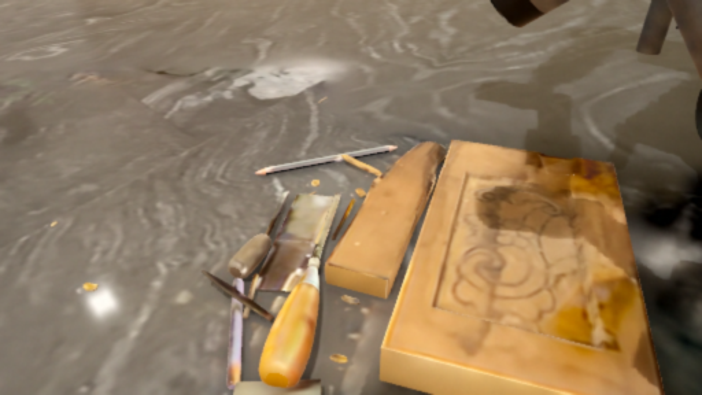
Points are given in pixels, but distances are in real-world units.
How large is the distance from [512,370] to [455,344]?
3.7 cm

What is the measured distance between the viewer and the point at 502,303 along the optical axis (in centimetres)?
36.1

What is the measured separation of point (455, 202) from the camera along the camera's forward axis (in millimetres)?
466

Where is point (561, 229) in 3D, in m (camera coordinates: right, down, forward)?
(0.182, 0.028, 0.433)

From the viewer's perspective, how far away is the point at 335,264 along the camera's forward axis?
41.5cm

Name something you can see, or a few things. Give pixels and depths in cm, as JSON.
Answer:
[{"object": "small gouge", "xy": [248, 259], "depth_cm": 42.2}, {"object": "wooden block", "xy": [383, 206], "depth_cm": 48.3}, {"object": "chisel", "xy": [298, 321], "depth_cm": 35.1}, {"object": "grey pencil", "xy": [374, 150], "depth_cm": 60.6}, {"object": "light wooden carved panel", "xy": [483, 321], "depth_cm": 34.6}]

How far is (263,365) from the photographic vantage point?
326mm

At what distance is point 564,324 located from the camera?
1.149ft

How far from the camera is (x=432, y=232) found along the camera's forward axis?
1.406 ft

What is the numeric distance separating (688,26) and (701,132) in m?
0.387

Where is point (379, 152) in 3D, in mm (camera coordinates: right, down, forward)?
(34, -54, 609)

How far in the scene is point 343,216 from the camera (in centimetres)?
49.9

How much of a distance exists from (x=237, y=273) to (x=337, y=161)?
220 millimetres

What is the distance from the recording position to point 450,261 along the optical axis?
405 mm

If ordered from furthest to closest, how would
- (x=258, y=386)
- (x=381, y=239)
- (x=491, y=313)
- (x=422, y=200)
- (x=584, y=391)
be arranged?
(x=422, y=200) → (x=381, y=239) → (x=491, y=313) → (x=258, y=386) → (x=584, y=391)

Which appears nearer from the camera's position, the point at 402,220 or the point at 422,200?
the point at 402,220

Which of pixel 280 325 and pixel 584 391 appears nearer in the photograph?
pixel 584 391

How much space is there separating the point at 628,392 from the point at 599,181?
0.249m
